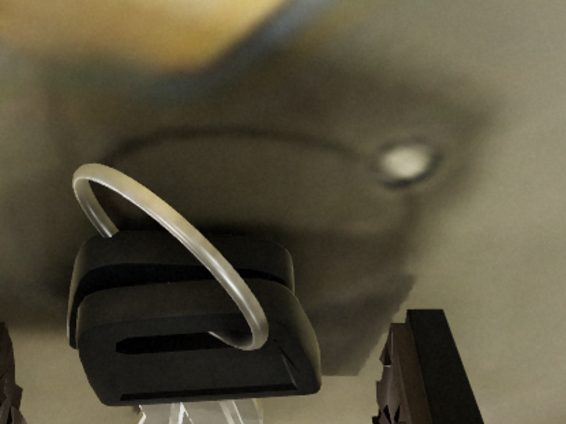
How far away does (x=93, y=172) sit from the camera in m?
0.10

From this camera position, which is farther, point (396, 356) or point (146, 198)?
point (396, 356)

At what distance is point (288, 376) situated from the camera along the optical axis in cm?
12.2

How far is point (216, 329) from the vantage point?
11.1 centimetres

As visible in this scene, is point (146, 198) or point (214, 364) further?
point (214, 364)

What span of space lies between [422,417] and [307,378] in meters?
0.01

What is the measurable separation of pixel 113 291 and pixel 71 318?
1.2 cm

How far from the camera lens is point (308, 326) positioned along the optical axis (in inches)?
4.69

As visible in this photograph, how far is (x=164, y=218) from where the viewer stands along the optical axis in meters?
0.09

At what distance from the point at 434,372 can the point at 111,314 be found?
34 mm

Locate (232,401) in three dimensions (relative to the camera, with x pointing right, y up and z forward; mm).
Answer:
(-6, -23, 132)

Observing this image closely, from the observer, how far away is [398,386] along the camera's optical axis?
0.384 ft

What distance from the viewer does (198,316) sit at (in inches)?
4.31

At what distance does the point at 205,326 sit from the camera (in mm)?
111

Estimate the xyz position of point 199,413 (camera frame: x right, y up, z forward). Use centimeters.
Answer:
(-1.0, -2.5, 13.4)

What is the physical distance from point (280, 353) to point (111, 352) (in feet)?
0.06

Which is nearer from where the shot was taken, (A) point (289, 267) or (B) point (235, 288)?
(B) point (235, 288)

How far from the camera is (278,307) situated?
0.11m

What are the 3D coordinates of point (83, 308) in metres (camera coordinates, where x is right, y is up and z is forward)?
(-0.021, -0.010, 0.113)
